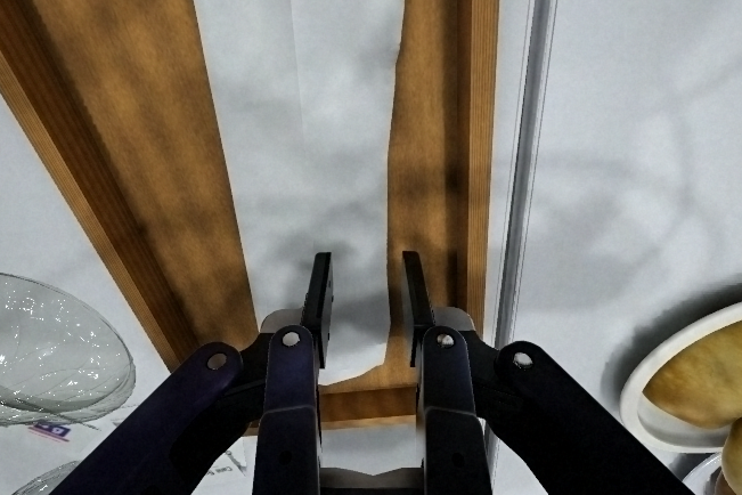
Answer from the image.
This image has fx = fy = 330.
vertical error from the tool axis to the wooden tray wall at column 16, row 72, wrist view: 7.5 cm up
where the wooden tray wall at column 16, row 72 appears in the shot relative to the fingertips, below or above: Above
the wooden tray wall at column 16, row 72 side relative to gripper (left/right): Left
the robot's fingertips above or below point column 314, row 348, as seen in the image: Above
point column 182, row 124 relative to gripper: 7.2 cm to the left / 5.4 cm up / 2.3 cm forward
